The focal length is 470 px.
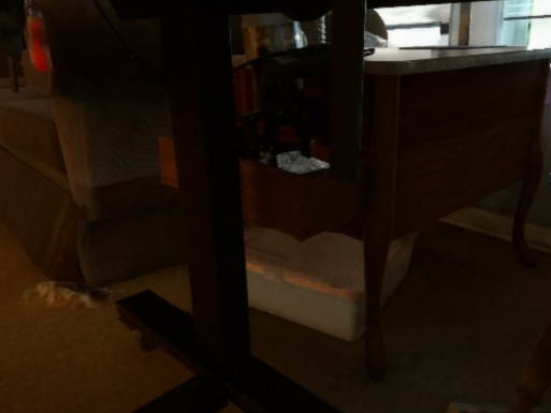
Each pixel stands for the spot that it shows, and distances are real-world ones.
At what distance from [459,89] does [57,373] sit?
0.903 metres

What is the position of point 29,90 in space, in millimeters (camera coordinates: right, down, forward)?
(-945, -447, 1846)

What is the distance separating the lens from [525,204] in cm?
111.2

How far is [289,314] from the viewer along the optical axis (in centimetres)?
100.4

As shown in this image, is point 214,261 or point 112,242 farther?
point 112,242

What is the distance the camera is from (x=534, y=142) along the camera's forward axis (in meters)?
1.058

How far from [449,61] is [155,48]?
23.00 inches

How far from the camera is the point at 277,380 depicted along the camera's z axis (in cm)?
67.6

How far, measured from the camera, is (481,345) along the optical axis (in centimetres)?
89.2

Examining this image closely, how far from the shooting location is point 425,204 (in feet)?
2.722

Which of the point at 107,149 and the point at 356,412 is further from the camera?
the point at 107,149

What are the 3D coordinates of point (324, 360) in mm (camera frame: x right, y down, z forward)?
(94, 293, 879)

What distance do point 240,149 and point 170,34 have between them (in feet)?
1.674

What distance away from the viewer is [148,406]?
26.21 inches

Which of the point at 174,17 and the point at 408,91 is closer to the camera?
the point at 174,17

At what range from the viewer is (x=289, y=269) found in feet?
3.106

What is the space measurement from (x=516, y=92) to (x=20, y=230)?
1.407 m
